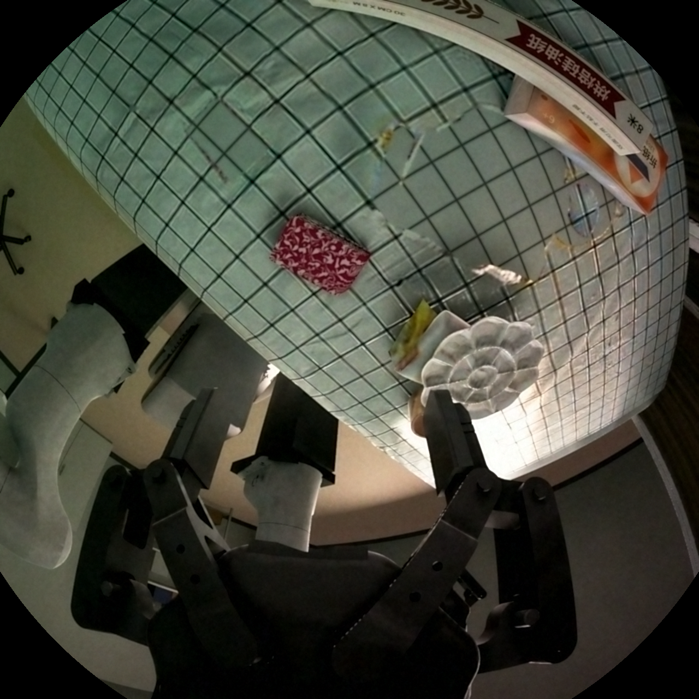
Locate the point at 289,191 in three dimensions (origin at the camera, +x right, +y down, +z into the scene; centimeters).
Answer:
(-6.2, -16.2, 25.8)

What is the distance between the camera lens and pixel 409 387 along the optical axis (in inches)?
17.08

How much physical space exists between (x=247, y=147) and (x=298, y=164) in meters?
0.058

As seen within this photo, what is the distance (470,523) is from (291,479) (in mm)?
552

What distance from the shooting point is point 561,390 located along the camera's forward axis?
0.432 m

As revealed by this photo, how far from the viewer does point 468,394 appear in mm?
358

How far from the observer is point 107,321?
1.088ft

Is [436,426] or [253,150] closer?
[436,426]

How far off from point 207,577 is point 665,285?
65.0 centimetres

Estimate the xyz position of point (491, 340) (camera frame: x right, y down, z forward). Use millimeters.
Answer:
(168, -11, 311)

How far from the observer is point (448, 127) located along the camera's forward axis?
0.675ft

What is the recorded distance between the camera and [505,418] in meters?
0.483

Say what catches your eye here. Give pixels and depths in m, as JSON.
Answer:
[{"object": "crimson patterned block", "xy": [296, 251], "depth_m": 0.284}, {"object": "flower shaped paint palette", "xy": [487, 385], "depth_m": 0.348}, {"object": "long white box", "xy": [519, 74], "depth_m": 0.127}]

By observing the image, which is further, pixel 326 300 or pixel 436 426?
pixel 326 300

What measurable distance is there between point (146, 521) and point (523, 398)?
54.2cm

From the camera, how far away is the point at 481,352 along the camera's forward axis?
12.82 inches

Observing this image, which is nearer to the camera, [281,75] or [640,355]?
[281,75]

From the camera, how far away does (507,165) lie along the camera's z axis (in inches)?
8.72
